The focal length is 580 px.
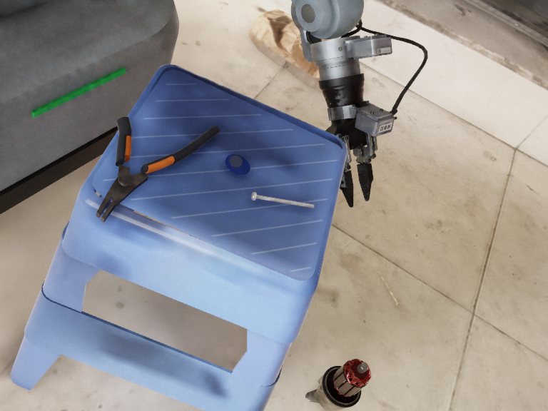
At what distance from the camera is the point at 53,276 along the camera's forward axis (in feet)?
1.93

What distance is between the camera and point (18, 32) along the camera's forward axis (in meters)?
0.73

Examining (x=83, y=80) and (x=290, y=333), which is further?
(x=83, y=80)

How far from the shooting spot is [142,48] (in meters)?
0.84

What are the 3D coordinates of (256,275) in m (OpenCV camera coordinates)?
(-0.016, 0.063, 0.521)

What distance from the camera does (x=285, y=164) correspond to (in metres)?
0.61

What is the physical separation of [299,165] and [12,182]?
41.7 cm

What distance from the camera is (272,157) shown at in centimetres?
61.1

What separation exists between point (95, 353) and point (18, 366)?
5.03 inches

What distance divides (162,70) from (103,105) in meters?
0.25

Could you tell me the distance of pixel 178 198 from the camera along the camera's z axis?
53.4 centimetres

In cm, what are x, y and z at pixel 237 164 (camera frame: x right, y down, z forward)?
(-3.6, -4.1, 58.1)

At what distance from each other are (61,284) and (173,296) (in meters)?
0.12

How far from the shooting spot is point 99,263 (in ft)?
1.79

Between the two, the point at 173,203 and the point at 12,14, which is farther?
the point at 12,14

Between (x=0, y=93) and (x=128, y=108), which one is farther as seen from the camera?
(x=128, y=108)

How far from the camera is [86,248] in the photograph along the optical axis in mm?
537
